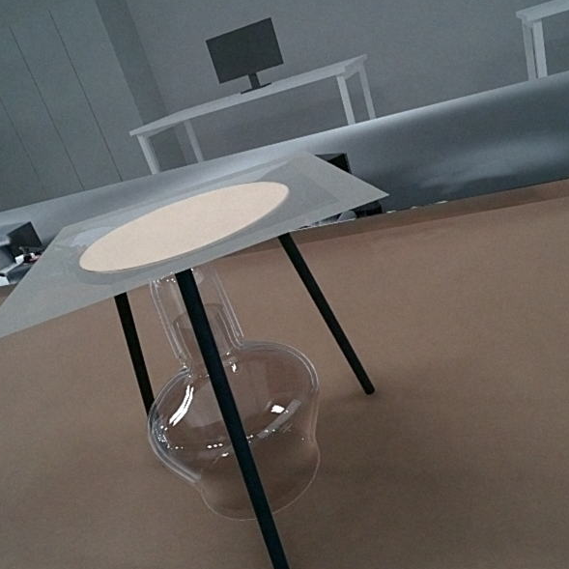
**Question:** What's the camera depth reading for the black tripod stand near (234, 429)?
**Answer:** I'd say 17.8 centimetres.

**Question:** Depth-wise, which is further back, the wire gauze near (132, 232) or the spot at (429, 400)?
**Answer:** The spot at (429, 400).

**Question:** Work out how far the spot at (416, 483) is from the camera's viewpoint.
**Answer:** Around 22.0 centimetres.

**Question:** From where this photo was taken, how far away is the spot at (433, 516)?
**Answer:** Roughly 20.3 centimetres.

**Question:** What's the spatial distance between the wire gauze near (132, 232) and the spot at (121, 307)?
**Answer:** It comes to 3.6 centimetres.

**Question:** What's the distance to the spot at (121, 307) from the camera position?
**Answer:** Around 23.3 centimetres.

**Question:** Between the spot at (429, 400) and the black tripod stand near (234, 429), how far is it?
**Answer:** I'd say 12.3 centimetres.

